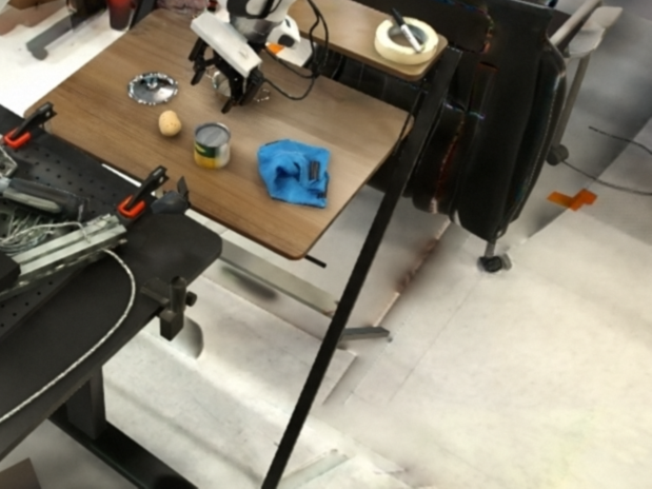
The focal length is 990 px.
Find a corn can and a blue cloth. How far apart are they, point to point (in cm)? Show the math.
Corn can: at (210, 158), depth ≈ 178.4 cm
Blue cloth: at (277, 162), depth ≈ 174.4 cm
Gap across the image ≈ 12.0 cm
Depth gap = 178.4 - 174.4 = 4.0 cm
Straight-line distance = √(gap across the image² + depth gap²) = √(12.0² + 4.0²) = 12.6 cm
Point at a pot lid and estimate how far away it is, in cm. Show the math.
Pixel: (144, 86)
Edges: (127, 87), (177, 87)
Apparent size = 177 - 127 = 50 px
Real size ≈ 9.9 cm
Distance from the camera = focal length × real size / apparent size = 990 × 9.9 / 50 = 196.0 cm
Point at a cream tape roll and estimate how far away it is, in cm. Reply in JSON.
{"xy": [429, 34], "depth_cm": 186.6}
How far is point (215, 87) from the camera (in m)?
1.919
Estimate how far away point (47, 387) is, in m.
1.384
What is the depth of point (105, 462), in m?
2.127
